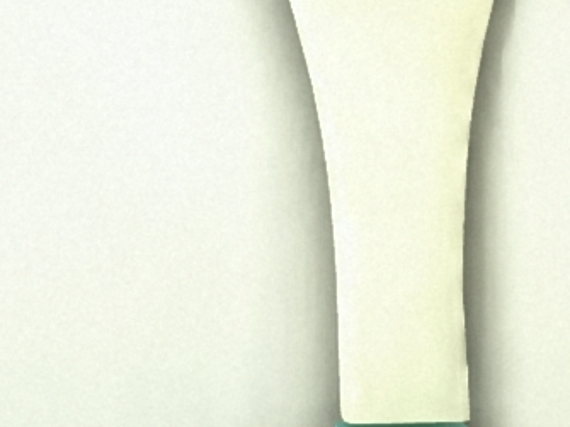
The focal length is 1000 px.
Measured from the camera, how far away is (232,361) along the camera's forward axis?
0.324ft

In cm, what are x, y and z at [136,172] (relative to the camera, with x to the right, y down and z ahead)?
(-1.5, -0.4, 9.9)

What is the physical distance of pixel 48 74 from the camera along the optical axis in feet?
0.33

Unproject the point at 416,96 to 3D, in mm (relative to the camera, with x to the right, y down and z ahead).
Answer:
(12, -11, 91)

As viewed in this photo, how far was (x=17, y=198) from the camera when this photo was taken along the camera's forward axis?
10.0cm

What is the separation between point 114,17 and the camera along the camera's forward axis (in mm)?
100

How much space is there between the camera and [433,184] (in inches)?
3.54

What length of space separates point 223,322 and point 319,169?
0.059 feet

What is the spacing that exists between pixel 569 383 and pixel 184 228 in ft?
0.13

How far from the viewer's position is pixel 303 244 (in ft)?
0.32

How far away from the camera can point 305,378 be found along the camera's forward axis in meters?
0.10

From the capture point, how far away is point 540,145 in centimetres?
9.8

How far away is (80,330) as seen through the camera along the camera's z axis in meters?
0.10

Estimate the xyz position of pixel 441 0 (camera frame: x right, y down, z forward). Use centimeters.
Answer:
(1.5, -2.0, 9.3)
